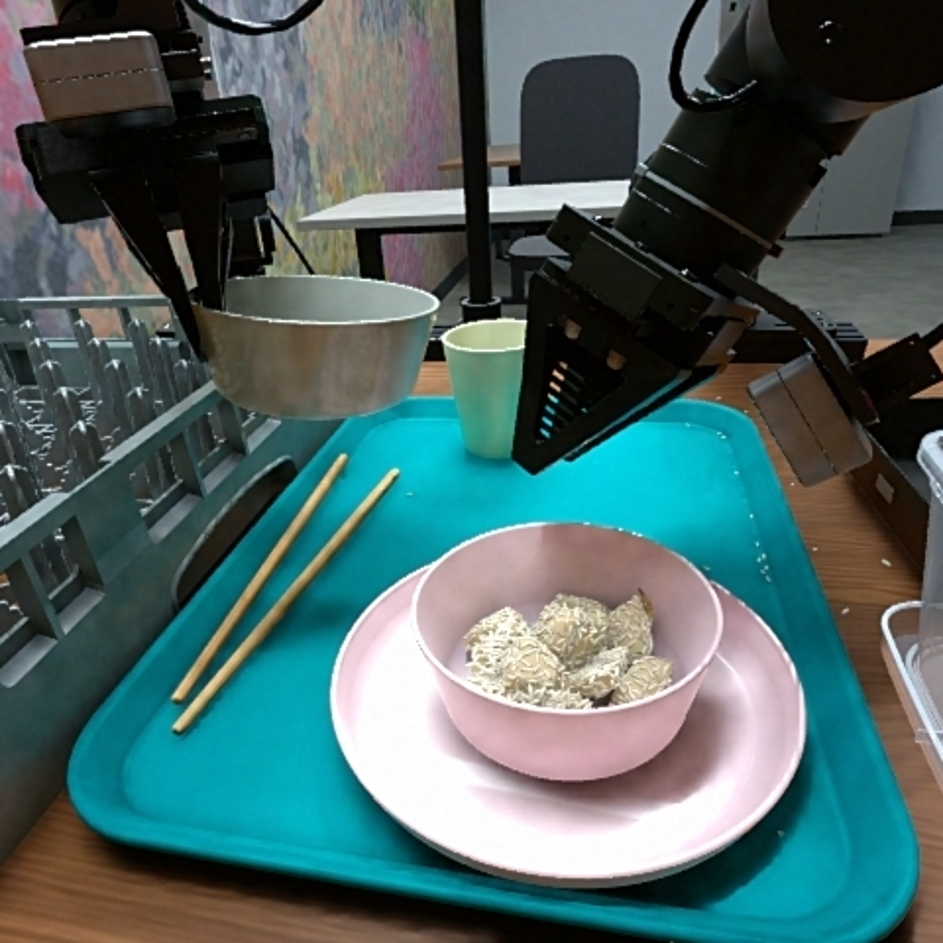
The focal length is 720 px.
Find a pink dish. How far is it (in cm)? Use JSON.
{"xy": [558, 554], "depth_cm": 33.6}
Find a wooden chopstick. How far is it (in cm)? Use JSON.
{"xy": [219, 643], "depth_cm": 34.8}
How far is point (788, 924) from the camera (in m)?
0.215
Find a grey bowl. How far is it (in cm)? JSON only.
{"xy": [321, 350], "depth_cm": 29.9}
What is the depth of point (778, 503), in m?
0.412
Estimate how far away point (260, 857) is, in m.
0.236
